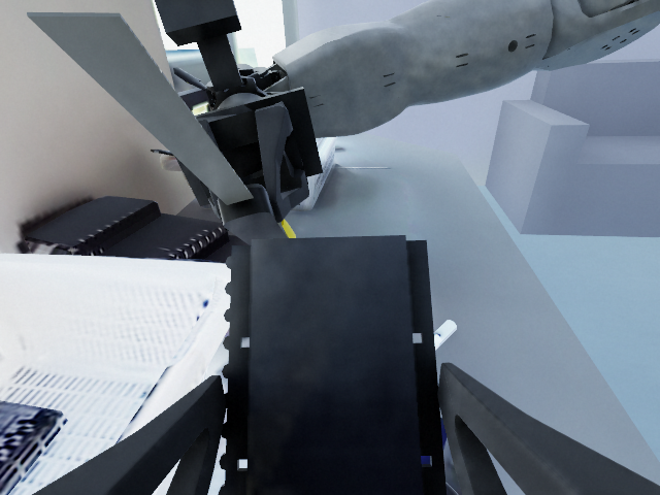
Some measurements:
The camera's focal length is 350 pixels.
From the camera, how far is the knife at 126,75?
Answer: Around 2.9 inches.
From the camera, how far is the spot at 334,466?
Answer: Around 3.9 inches.
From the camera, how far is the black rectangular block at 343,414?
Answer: Around 4.0 inches.
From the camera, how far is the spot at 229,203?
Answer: Around 6.4 inches.
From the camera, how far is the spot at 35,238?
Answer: Around 15.4 inches.
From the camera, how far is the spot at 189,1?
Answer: Around 7.7 inches.
